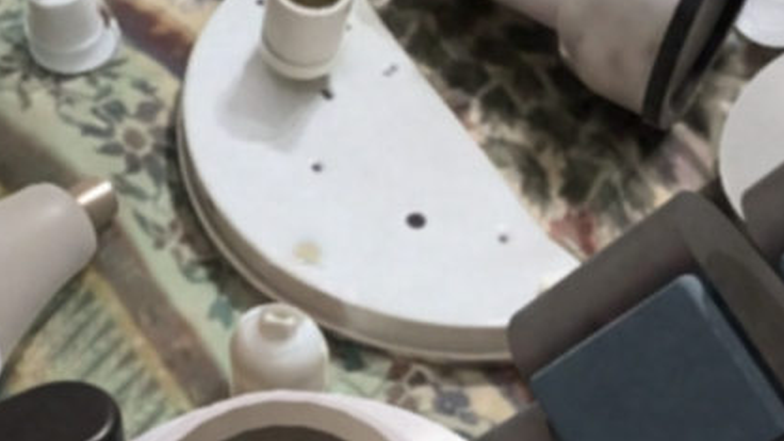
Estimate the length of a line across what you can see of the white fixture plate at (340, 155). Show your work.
Real size ≈ 13.1 cm
Edges: (237, 275), (452, 112)
Size in the image = √((452 − 237)² + (275 − 112)²) = 270 px
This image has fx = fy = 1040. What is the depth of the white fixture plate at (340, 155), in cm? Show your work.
Depth = focal length × real size ÷ size in the image = 1040 × 13.1 ÷ 270 = 50.5 cm
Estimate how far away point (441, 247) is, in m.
0.463
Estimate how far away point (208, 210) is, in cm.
48.7
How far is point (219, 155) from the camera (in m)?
0.481
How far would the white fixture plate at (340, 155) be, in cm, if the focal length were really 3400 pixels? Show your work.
Depth = focal length × real size ÷ size in the image = 3400 × 13.1 ÷ 270 = 165.0 cm
